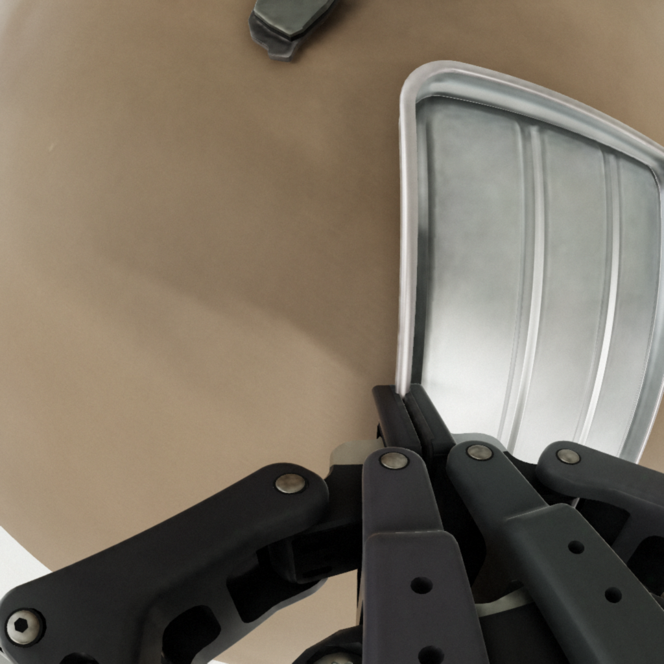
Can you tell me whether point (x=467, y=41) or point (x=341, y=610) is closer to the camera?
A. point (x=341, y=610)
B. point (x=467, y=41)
B
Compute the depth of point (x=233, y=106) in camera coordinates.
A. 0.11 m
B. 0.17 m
A
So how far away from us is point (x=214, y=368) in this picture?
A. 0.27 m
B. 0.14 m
B
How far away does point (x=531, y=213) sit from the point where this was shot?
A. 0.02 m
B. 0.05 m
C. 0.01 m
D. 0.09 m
D
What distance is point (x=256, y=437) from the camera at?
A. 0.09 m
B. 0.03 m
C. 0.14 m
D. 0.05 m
C
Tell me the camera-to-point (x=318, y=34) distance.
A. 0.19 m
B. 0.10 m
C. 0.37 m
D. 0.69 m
B
